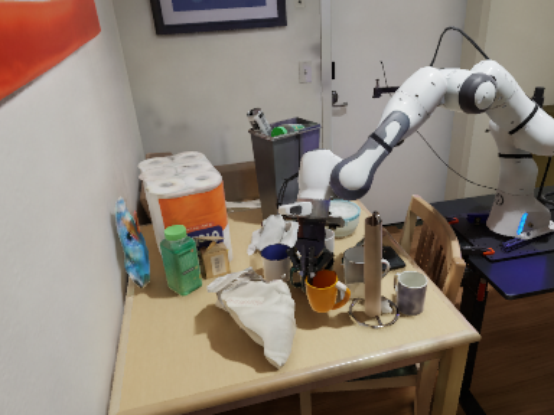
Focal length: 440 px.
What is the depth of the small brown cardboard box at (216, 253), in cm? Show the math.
Physical size ≈ 8.3 cm
Opposite edges: (200, 258), (227, 251)
Apparent size = √((227 - 200)² + (258 - 251)²) = 28 px
Depth = focal length × physical size / apparent size = 440 × 8.3 / 28 = 130.4 cm
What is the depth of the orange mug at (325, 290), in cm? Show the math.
Physical size ≈ 9.9 cm
Opposite edges: (307, 296), (345, 285)
Apparent size = √((345 - 307)² + (296 - 285)²) = 40 px
Depth = focal length × physical size / apparent size = 440 × 9.9 / 40 = 108.9 cm
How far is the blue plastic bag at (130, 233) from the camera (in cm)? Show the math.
Physical size ≈ 26.1 cm
Opposite edges: (124, 202), (142, 288)
Apparent size = √((142 - 124)² + (288 - 202)²) = 88 px
Depth = focal length × physical size / apparent size = 440 × 26.1 / 88 = 130.5 cm
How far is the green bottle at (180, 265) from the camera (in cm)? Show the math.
Physical size ≈ 10.1 cm
Opposite edges: (164, 269), (199, 262)
Apparent size = √((199 - 164)² + (269 - 262)²) = 36 px
Depth = focal length × physical size / apparent size = 440 × 10.1 / 36 = 123.4 cm
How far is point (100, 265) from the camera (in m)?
1.116
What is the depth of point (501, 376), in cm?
194.8
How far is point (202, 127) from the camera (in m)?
2.360
